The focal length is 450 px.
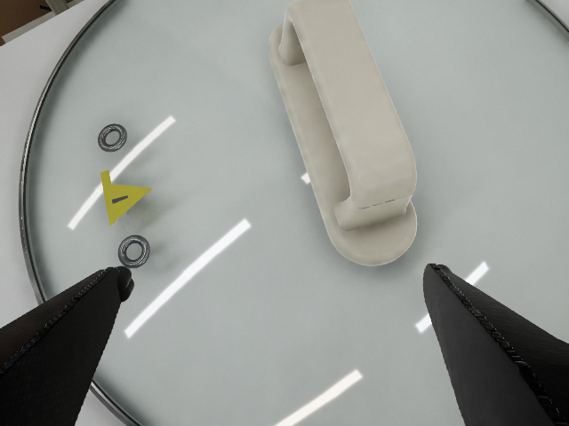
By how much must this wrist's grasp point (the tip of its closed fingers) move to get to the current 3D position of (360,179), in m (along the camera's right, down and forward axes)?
(0.026, -0.023, 0.059)

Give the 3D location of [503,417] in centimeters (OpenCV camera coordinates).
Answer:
(2.5, 2.4, 5.2)

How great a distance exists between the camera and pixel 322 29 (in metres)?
0.161

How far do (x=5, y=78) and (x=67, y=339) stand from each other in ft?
0.708

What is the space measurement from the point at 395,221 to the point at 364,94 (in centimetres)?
5.0

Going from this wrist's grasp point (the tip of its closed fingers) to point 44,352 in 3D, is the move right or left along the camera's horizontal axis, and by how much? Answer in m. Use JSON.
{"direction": "left", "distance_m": 0.029}

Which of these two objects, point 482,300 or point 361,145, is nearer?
point 482,300

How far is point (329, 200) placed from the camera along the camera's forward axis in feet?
0.579

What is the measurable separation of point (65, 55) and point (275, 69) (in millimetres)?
109

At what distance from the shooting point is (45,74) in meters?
0.229

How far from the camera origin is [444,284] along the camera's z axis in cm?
7.3

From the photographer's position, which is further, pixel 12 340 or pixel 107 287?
pixel 107 287

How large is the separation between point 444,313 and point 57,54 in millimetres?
235

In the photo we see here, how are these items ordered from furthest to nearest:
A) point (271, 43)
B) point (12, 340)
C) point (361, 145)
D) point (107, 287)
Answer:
point (271, 43) → point (361, 145) → point (107, 287) → point (12, 340)

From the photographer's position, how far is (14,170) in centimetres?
21.2

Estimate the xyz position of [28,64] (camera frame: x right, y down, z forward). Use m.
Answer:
(-0.130, -0.075, 0.230)

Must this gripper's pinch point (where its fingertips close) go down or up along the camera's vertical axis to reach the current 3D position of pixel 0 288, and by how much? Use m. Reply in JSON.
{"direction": "down", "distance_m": 0.020}

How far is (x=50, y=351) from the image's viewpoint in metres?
0.058

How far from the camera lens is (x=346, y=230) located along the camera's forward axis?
17.2 centimetres

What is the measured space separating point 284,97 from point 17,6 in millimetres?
1258

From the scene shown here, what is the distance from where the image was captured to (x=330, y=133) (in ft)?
0.609

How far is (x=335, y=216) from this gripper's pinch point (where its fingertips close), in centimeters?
9.1

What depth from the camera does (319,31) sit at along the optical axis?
0.161 metres

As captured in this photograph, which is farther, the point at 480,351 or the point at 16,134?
the point at 16,134

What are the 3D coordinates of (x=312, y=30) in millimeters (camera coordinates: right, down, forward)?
(10, -65, 161)

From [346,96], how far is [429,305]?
0.091 meters

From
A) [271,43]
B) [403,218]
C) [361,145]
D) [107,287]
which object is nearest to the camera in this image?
[107,287]
